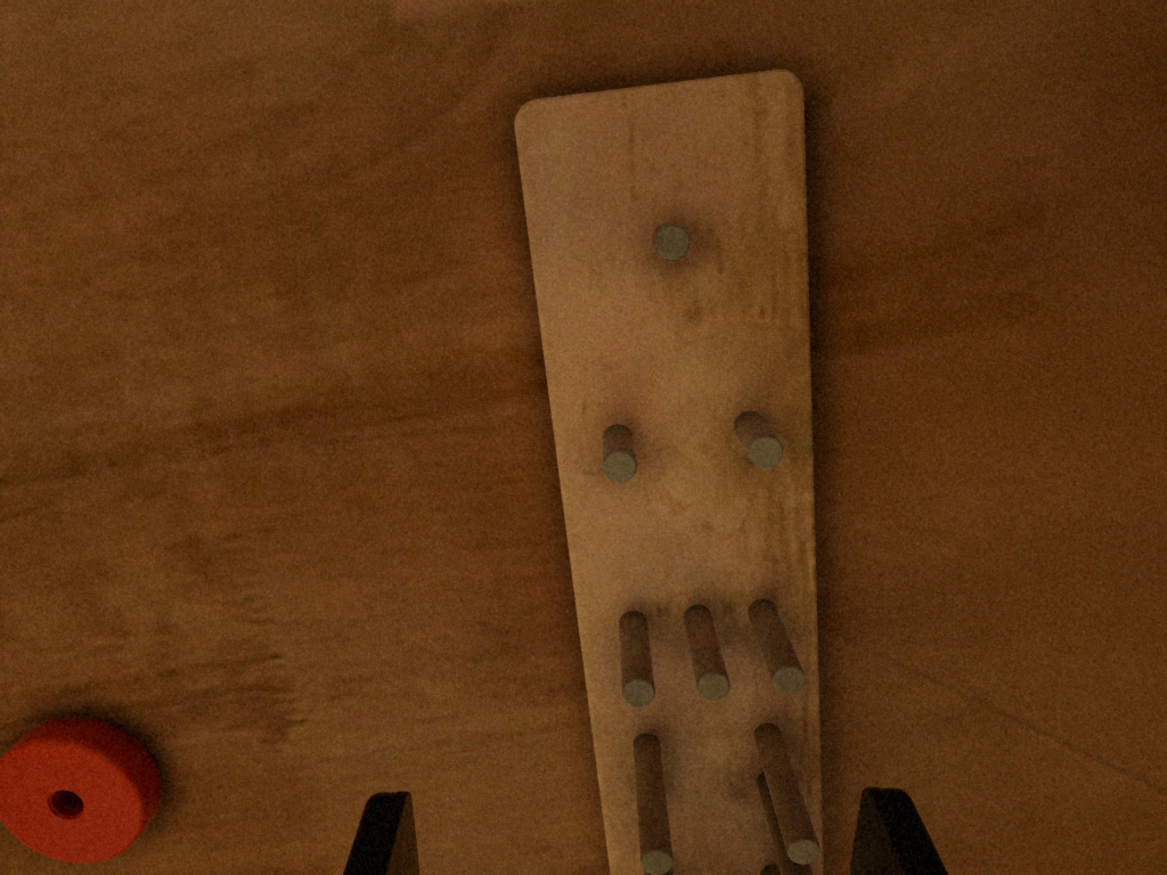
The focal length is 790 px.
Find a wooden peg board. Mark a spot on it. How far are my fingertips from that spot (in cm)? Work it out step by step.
Where the fingertips would meet: at (632, 791), depth ~ 13.4 cm
Wooden peg board: at (662, 301), depth ~ 15.1 cm
Ahead = object depth - fingertip depth = 15.1 - 13.4 = 1.7 cm
Right of the fingertips ~ 0.7 cm
Down from the fingertips ~ -8.6 cm
Distance = sqrt(ahead**2 + right**2 + down**2) = sqrt(1.7**2 + 0.7**2 + (-8.6)**2) = 8.8 cm
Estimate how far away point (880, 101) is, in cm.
15.1
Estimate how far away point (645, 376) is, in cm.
15.5
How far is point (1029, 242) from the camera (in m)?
0.158
